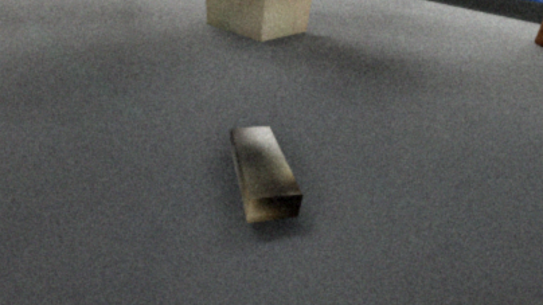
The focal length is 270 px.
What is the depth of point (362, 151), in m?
0.099
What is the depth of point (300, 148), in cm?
9.9
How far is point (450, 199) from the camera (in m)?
0.081
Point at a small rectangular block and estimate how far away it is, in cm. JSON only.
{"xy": [268, 194], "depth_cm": 6.7}
